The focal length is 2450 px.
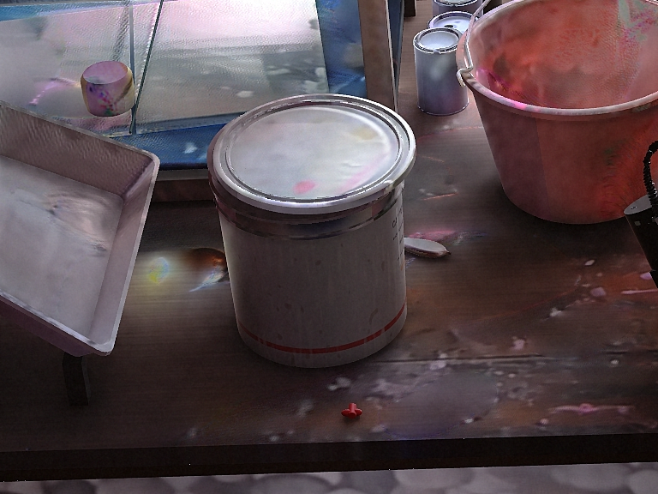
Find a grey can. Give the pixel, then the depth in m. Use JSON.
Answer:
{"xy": [440, 37], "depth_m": 2.628}

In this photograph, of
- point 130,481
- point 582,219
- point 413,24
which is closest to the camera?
point 582,219

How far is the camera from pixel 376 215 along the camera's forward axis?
2.221 m

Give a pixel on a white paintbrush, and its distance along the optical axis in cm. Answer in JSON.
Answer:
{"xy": [428, 250], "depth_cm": 242.7}

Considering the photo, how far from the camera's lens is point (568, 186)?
7.926 feet

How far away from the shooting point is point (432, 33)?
8.648 feet

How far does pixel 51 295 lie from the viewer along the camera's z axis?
2.292m

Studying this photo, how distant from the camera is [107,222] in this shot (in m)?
2.413

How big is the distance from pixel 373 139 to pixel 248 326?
0.217 m

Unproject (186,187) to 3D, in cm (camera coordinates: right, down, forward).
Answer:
(-14.7, -6.1, 252.7)

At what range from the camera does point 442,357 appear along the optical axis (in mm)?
2298

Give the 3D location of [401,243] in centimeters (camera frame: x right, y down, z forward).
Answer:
(6.8, -0.3, 229.0)

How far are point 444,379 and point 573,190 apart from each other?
0.268 meters

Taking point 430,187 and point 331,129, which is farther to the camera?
point 430,187

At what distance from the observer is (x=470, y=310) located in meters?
2.354

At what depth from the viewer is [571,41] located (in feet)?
8.346

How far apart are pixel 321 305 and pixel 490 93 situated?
0.286 meters

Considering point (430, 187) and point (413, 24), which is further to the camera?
point (413, 24)

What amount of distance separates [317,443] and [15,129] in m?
0.472
